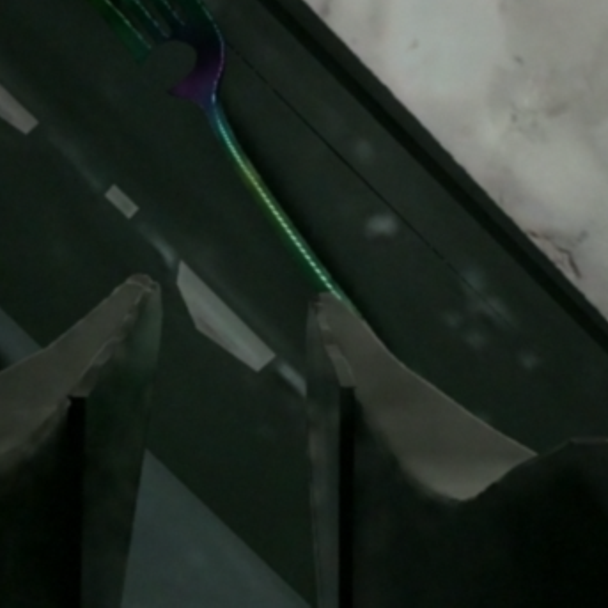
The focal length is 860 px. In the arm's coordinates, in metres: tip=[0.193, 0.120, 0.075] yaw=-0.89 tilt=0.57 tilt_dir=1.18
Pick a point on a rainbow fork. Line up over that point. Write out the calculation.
Rainbow fork: pixel (208, 32)
Spot straight below the gripper: (354, 133)
Gap right in the picture ~ -0.040 m
Gap up in the picture ~ 0.022 m
Picture right, in the arm's axes = (cos(yaw), sin(yaw)) = (cos(-0.89), sin(-0.89)) = (0.629, -0.777)
Picture up, in the arm's axes = (-sin(yaw), cos(yaw)) = (0.777, 0.629)
Move = gap right * picture right + gap up * picture up = -0.040 * (0.629, -0.777) + 0.022 * (0.777, 0.629) = (-0.008, 0.045) m
New position = tip + move = (0.193, 0.120) + (-0.008, 0.045) = (0.185, 0.165) m
Length of the move = sqrt((-0.008)**2 + 0.045**2) = 0.046 m
Lined up to begin with (within 0.02 m)? 0.046 >= 0.02, so no
